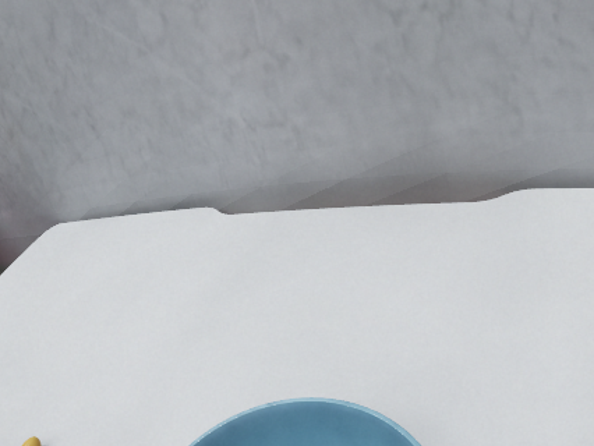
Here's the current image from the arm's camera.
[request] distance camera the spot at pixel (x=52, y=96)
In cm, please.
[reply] ~66.6 cm.
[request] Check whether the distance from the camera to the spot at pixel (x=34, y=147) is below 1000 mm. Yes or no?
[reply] Yes.
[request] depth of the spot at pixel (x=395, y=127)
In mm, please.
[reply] ~491 mm.
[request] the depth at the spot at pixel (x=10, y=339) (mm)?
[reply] ~534 mm.
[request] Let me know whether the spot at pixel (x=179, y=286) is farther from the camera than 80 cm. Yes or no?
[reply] No.
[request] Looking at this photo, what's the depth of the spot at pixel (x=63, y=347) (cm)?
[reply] ~47.7 cm.
